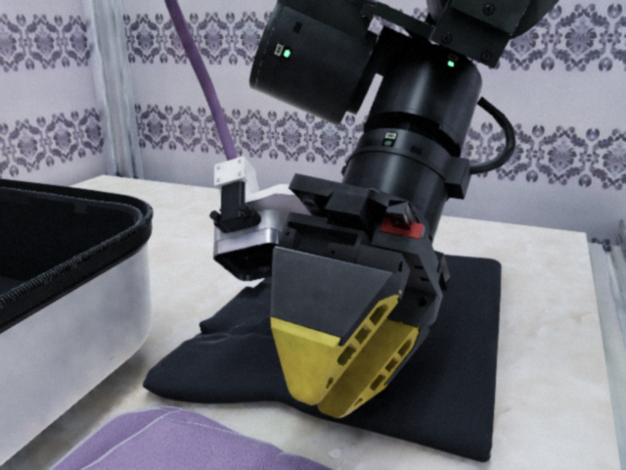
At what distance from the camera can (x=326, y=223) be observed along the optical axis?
0.258m

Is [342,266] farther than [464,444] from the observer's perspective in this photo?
No

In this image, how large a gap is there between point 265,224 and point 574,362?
0.784ft

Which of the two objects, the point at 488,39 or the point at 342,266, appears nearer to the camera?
the point at 342,266

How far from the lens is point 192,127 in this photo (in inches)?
33.11

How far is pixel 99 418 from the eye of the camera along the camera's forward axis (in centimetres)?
32.5

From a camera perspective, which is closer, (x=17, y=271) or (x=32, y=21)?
(x=17, y=271)

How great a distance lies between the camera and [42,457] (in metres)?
0.296

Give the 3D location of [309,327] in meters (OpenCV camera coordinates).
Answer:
(-0.001, 0.040, 0.233)

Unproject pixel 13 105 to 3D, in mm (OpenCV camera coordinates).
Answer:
(-396, -171, 714)

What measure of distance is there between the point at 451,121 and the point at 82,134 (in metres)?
0.693

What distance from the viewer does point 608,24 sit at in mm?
590

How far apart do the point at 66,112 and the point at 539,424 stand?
2.447ft

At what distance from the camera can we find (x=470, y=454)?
284 mm

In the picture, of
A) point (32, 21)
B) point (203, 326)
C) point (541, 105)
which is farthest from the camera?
point (32, 21)

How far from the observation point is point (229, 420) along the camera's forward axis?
1.058 ft

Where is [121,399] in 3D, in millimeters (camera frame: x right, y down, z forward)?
(-121, 104, 342)

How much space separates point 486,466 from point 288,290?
14.9 cm

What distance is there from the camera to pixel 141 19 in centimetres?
81.0

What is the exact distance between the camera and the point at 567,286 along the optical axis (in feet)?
1.587

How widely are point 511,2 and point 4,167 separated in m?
0.680

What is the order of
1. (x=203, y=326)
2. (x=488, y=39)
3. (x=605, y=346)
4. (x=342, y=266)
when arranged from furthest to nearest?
(x=605, y=346), (x=203, y=326), (x=488, y=39), (x=342, y=266)

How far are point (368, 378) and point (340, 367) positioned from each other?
0.137 feet
